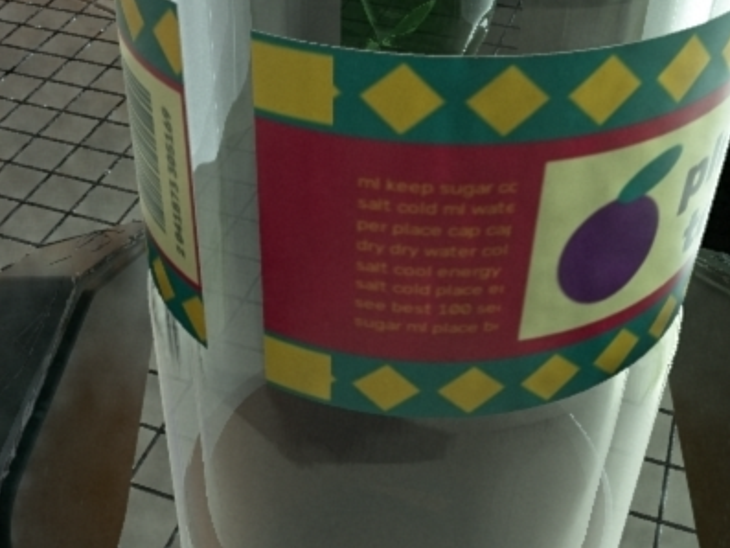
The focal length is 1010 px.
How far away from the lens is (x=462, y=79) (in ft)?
0.20

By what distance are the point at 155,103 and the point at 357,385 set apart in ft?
0.09

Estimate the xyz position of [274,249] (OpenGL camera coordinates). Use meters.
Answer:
(-0.006, 0.002, -0.073)

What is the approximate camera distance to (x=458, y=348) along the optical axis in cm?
7.5

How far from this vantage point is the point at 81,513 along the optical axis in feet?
0.26

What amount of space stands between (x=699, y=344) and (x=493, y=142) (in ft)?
0.14

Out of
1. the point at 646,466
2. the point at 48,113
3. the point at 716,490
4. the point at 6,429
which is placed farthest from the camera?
the point at 48,113

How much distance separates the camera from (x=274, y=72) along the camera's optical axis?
0.209 feet

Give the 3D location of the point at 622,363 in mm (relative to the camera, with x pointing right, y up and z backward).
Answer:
(21, -7, -83)

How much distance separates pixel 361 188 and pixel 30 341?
0.03 meters

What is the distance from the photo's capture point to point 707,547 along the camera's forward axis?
9.3 cm

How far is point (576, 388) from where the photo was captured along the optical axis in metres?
0.08

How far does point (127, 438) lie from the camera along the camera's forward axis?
0.10 metres

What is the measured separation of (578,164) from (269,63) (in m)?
0.02

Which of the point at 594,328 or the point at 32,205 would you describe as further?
the point at 32,205

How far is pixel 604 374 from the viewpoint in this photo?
0.08m

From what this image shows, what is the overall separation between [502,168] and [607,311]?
18 millimetres

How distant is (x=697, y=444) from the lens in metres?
0.10

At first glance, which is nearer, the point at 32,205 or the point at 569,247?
the point at 569,247

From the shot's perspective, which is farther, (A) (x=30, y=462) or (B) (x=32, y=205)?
(B) (x=32, y=205)

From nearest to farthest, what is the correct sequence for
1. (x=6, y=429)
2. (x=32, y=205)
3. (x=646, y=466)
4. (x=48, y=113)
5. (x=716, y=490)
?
1. (x=6, y=429)
2. (x=716, y=490)
3. (x=646, y=466)
4. (x=32, y=205)
5. (x=48, y=113)

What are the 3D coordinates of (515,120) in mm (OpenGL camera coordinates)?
(9, 10, -63)
